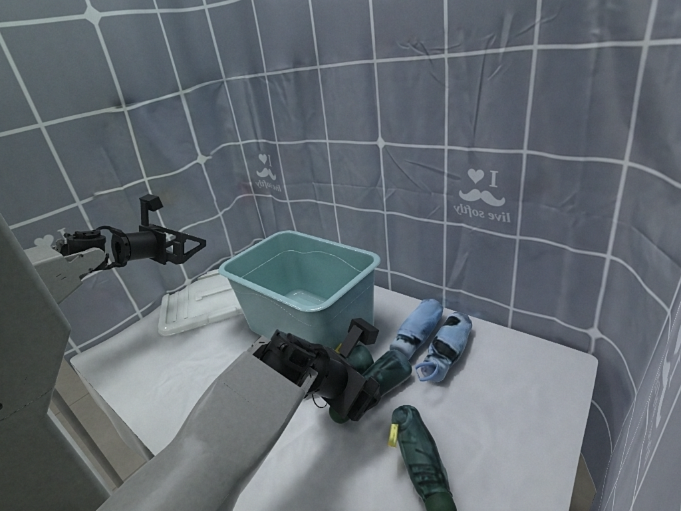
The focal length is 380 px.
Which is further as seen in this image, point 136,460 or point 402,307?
point 136,460

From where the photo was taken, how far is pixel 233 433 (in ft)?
1.208

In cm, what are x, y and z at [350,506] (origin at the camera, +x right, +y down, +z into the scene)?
(1.4, 35.7, 54.1)

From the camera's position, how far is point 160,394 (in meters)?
0.772

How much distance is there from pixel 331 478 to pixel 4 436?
0.411m

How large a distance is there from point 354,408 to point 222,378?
0.805 feet

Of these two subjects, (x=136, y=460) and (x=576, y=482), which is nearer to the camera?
(x=576, y=482)

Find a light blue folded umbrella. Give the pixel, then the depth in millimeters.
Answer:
(406, 340), 748 millimeters

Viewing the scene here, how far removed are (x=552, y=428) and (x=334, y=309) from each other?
1.317ft

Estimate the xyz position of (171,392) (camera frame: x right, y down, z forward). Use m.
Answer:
(-0.343, 0.279, 0.771)

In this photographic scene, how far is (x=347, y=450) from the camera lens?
2.014 feet

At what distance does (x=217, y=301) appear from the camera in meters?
1.010

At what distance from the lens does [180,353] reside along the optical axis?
0.871 m

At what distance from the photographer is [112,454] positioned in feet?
4.980

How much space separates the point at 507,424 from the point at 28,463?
0.643 m

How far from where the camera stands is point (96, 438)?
5.242 feet

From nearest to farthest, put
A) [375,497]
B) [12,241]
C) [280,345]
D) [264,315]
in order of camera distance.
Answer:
[12,241] < [280,345] < [375,497] < [264,315]

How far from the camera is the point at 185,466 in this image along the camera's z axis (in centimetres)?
33.1
